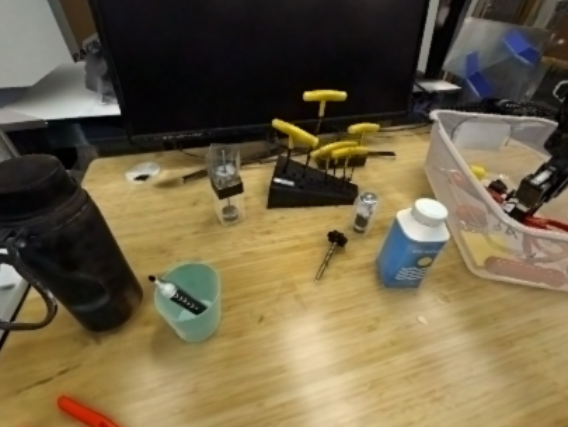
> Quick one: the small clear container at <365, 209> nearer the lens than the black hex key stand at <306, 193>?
yes
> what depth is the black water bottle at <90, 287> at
29.6 centimeters
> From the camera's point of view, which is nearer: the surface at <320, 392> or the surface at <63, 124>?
the surface at <320, 392>
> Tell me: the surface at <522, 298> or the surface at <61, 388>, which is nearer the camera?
the surface at <61, 388>
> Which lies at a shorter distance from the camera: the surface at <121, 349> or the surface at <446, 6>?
the surface at <121, 349>
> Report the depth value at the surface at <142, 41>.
48.2 centimeters
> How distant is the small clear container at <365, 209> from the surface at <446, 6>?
104.1 centimeters
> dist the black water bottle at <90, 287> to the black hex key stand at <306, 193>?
38.1 centimeters
